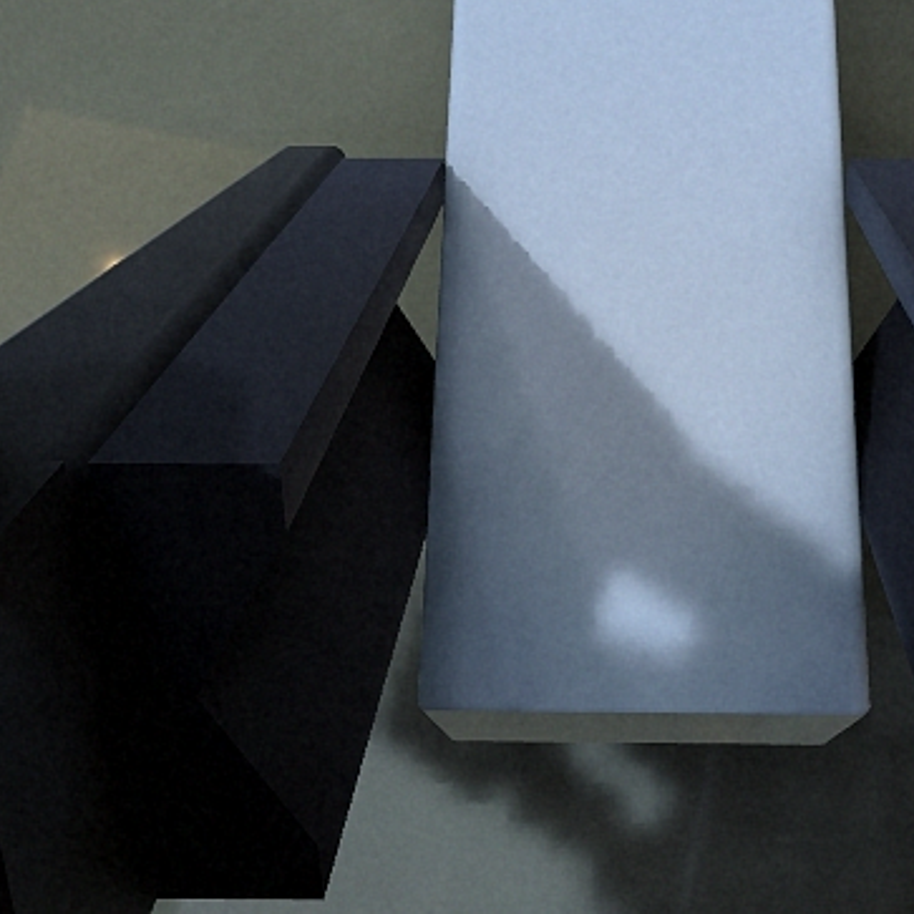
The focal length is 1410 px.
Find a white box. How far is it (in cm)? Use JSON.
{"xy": [610, 127], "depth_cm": 10.5}
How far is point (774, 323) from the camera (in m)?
0.100
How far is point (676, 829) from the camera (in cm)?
13.1
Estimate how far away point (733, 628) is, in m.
0.093
